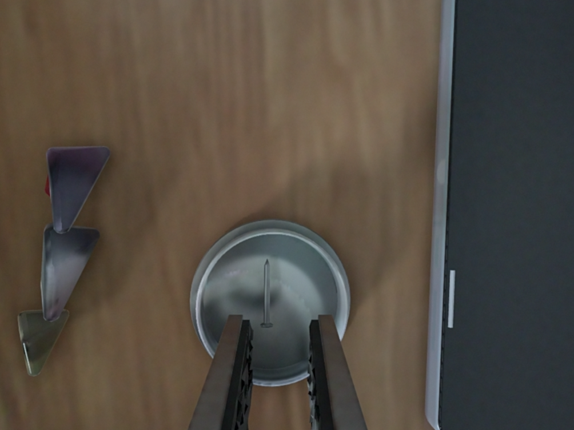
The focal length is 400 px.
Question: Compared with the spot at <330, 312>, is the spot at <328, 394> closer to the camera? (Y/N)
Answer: Y

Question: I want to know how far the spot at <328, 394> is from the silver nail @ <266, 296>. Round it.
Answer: 6 centimeters

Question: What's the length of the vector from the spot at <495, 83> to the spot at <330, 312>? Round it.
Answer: 10 centimeters

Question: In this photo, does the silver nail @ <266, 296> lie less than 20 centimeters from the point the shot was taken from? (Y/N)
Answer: Y

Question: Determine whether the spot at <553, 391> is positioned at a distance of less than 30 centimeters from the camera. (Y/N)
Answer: Y

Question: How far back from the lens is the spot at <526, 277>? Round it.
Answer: 15 centimeters

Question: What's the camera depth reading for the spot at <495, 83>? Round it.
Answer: 15 centimeters

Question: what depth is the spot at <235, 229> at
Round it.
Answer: 14 centimeters

